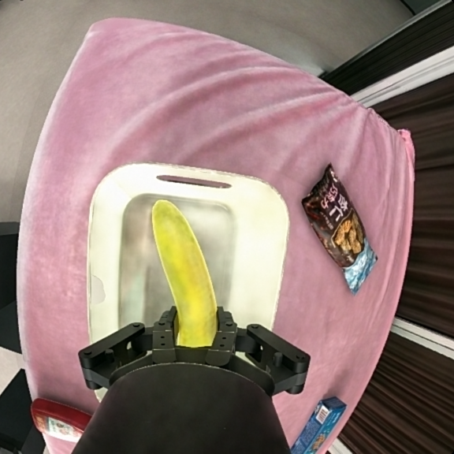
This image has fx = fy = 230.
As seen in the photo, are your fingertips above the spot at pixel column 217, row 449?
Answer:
yes
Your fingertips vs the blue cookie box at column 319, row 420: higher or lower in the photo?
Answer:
higher
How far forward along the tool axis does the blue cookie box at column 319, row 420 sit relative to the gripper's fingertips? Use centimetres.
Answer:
about 11.9 centimetres
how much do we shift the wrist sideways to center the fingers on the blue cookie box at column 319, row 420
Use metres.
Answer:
right 0.248 metres
